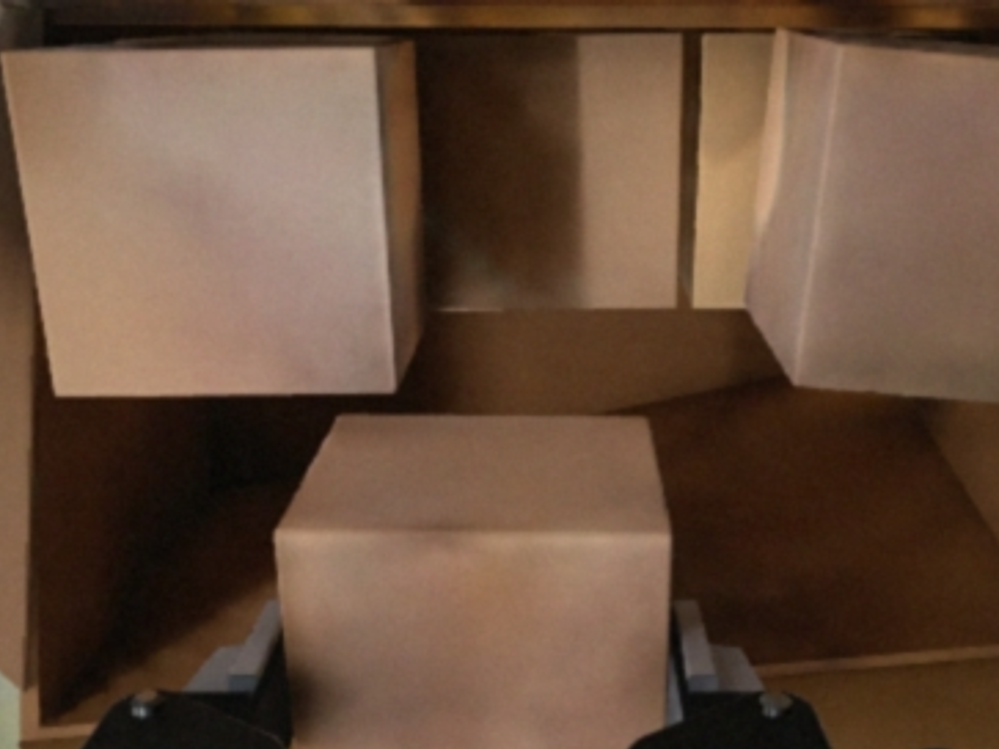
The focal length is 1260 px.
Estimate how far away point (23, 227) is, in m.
0.231
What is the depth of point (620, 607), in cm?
18.5
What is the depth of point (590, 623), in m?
0.186
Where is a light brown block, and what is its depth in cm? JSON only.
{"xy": [425, 651], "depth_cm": 18.7}
